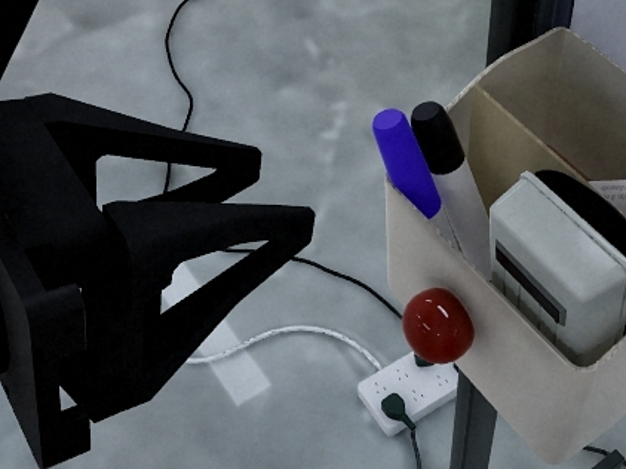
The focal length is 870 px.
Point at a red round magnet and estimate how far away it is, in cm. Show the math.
Position in the image: (432, 333)
Edges: (410, 299), (464, 353)
Apparent span = √((464 - 410)² + (353 - 299)²) = 76 px
Physical span ≈ 3.0 cm
Distance from the camera = focal length · physical span / apparent span = 870 · 3.0 / 76 = 34.3 cm
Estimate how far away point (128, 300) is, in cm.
23.8
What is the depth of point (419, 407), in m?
1.29
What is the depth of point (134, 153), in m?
0.28
